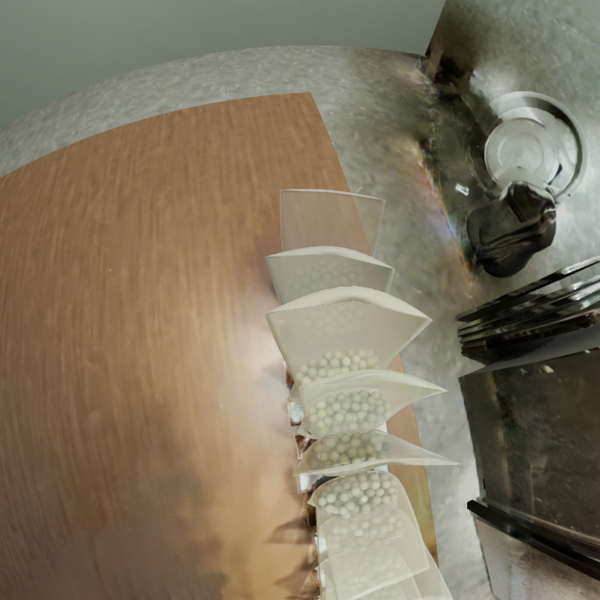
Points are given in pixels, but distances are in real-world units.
line length point (x=305, y=479) to point (x=313, y=483) = 8 mm
sensor-to-point (x=305, y=479) distance = 238 mm
point (x=307, y=511) depth = 228 mm
measured depth of point (x=515, y=537) = 604 mm
